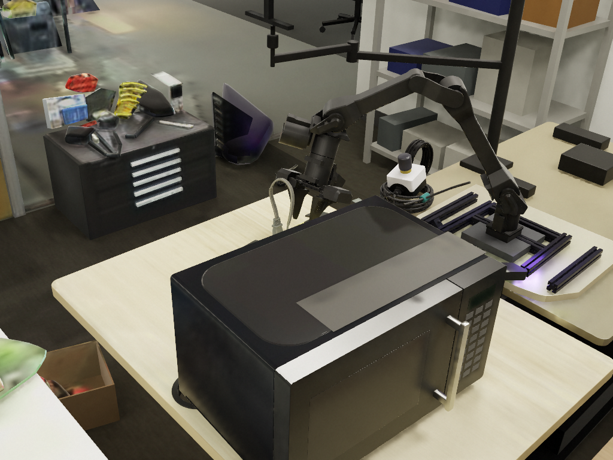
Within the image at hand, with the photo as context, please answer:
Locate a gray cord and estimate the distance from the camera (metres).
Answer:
(270,191), 1.500 metres

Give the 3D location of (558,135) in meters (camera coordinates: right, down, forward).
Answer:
(0.799, -0.301, 2.197)

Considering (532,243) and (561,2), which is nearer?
(532,243)

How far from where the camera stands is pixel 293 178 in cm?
156.5

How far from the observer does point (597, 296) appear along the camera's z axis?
1.499 meters

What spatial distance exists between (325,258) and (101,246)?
218.0 centimetres

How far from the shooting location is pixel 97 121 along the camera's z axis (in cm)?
316.5

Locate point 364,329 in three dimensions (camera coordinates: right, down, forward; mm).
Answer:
(80, 135, 945)

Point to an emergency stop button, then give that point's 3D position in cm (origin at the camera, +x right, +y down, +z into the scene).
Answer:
[407, 176], at (25.7, -13.6, 175.6)

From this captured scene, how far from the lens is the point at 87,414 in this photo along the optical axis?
2131mm

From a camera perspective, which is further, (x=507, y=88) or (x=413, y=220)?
(x=507, y=88)

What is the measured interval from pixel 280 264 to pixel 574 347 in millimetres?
631

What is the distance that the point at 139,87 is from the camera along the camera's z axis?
10.616 ft

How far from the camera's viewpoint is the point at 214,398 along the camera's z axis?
41.44 inches

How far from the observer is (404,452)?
1091mm

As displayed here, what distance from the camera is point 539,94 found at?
3138 mm

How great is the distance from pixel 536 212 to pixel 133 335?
1052mm

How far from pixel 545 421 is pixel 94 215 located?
7.734 feet

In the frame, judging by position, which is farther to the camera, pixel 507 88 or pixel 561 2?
pixel 561 2
